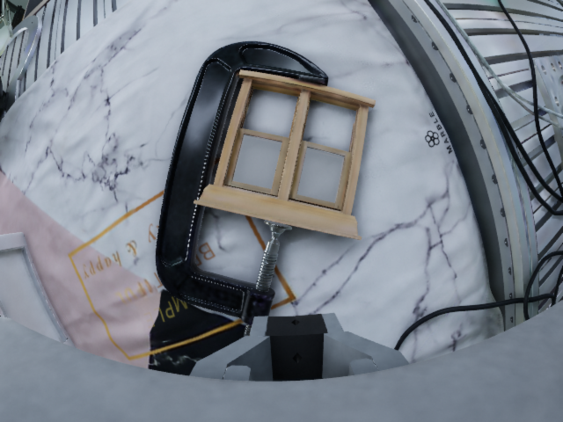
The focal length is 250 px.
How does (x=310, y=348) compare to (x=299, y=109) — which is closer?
(x=310, y=348)

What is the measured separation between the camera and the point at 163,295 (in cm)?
25.5

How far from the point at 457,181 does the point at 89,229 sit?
0.461 m

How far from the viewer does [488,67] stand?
169mm

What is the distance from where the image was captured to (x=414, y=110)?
0.242 m

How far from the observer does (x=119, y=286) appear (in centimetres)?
25.4

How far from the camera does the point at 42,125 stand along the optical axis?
0.242 meters

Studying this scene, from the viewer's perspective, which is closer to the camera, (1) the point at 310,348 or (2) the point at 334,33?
(1) the point at 310,348

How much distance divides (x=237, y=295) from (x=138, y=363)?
20.0 centimetres

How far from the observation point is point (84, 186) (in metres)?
0.250

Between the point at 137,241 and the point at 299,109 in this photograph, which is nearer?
the point at 299,109

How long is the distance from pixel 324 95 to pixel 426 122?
0.413ft

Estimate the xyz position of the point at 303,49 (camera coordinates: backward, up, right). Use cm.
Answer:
(-24.2, 18.5, 2.6)

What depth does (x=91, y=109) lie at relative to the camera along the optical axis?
0.804 ft

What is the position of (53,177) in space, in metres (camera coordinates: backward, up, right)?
(-0.249, 0.049, -0.331)

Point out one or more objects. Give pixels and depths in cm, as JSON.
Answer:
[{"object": "thin black cable", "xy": [533, 87], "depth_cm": 14.7}, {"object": "wooden window", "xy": [291, 166], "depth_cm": 23.2}, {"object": "power cable", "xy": [439, 313], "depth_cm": 23.1}]

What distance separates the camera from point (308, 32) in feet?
0.796

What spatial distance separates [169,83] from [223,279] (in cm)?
23.2
